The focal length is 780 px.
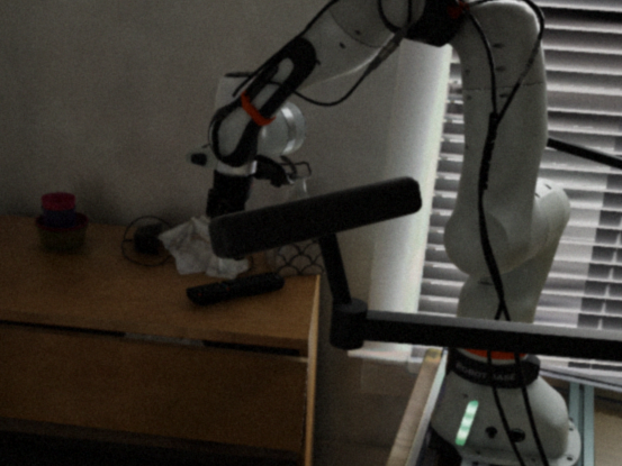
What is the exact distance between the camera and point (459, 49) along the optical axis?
1.038 metres

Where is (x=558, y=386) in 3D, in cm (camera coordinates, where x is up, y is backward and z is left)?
(-27.3, -138.8, -43.8)

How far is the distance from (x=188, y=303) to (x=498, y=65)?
817mm

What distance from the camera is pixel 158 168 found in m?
1.902

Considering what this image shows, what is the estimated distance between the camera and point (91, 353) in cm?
149.6

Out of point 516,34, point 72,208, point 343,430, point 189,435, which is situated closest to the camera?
point 516,34

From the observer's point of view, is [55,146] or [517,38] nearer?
[517,38]

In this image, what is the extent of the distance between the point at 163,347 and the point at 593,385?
78.0 cm

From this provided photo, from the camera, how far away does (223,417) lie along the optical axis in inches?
60.26

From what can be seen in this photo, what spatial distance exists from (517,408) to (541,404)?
0.037 metres

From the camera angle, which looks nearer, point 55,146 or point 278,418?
point 278,418

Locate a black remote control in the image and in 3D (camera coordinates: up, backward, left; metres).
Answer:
[241,288], at (-0.112, -1.576, 0.141)

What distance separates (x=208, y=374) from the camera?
1.494 meters

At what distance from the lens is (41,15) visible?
1.792 m

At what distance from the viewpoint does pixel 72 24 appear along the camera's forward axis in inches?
70.62

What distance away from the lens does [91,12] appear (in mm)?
1781

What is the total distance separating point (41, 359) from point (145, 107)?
0.657 m

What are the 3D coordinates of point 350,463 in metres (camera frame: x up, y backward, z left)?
(-0.634, -2.145, -0.108)
